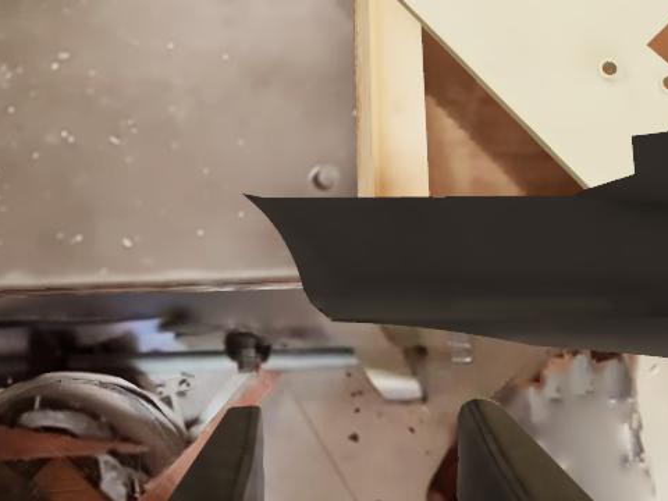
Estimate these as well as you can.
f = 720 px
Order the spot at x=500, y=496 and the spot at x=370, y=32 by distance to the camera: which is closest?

The spot at x=500, y=496.

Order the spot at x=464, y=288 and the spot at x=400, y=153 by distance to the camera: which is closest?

The spot at x=464, y=288.

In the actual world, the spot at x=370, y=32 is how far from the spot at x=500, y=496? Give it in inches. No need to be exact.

About 5 in.

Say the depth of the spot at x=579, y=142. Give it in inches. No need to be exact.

About 7 in.

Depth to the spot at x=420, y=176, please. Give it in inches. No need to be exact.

About 7 in.

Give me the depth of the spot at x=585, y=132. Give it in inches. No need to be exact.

About 7 in.

